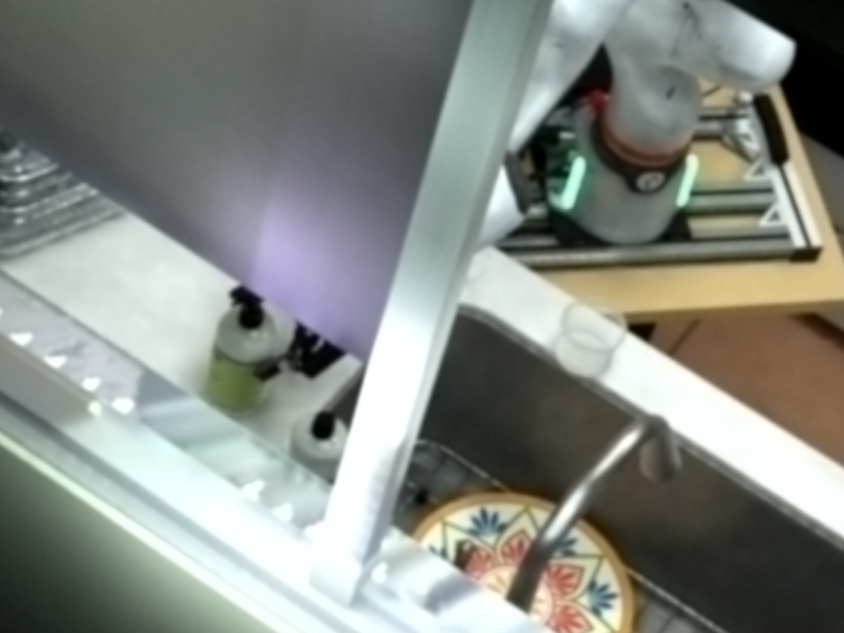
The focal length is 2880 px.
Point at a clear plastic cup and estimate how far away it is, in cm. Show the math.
Location: (586, 328)
Edge pixels: (570, 372), (605, 302)
Size in the image = sqrt((605 - 570)^2 + (372 - 302)^2) = 78 px
True size ≈ 8.8 cm
Depth = focal length * true size / size in the image = 2880 * 8.8 / 78 = 324.9 cm
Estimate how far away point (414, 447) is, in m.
3.458
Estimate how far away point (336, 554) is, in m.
2.523
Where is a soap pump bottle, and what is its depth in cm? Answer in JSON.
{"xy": [232, 340], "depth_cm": 303.2}
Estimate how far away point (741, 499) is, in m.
3.239
